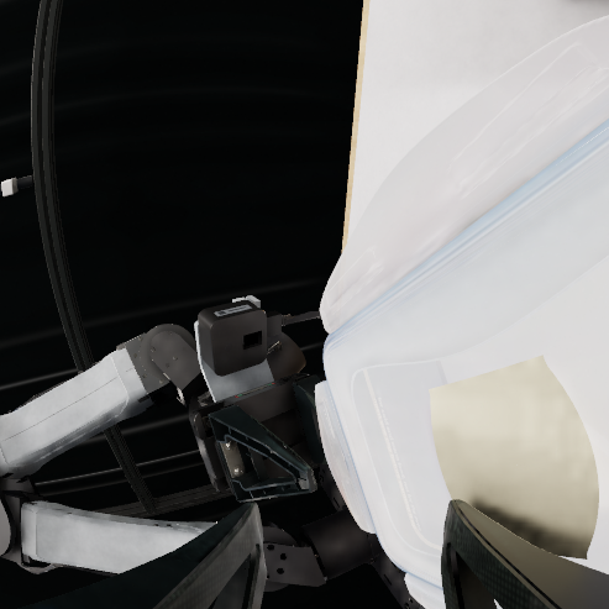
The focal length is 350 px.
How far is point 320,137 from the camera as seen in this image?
96.6cm

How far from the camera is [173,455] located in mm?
1245

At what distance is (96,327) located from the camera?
94.7cm

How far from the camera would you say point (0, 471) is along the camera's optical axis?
8.21 inches

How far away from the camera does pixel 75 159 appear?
709mm

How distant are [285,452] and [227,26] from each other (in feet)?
3.416

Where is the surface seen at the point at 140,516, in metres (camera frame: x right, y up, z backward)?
(-0.600, -0.732, -0.983)

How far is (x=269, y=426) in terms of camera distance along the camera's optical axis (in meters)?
0.243

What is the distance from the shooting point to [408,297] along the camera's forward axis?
9.9 centimetres

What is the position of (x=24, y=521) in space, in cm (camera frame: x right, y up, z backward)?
(-25.5, -18.3, -19.6)

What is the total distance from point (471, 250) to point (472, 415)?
0.041 m

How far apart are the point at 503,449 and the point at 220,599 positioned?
80 mm

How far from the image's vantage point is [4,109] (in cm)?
58.2

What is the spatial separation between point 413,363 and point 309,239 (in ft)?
3.443

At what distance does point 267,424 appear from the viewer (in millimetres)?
242

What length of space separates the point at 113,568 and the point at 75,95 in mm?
992

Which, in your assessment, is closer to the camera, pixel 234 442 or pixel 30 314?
pixel 234 442

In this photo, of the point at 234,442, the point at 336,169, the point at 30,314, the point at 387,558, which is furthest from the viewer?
the point at 336,169

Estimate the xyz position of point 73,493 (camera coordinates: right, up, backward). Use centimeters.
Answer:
(-95.7, -73.5, -105.6)

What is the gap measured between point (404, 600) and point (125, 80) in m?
1.137

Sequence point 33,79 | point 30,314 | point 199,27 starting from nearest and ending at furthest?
point 33,79 < point 199,27 < point 30,314

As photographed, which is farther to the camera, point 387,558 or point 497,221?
point 387,558

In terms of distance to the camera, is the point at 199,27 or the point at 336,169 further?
the point at 336,169
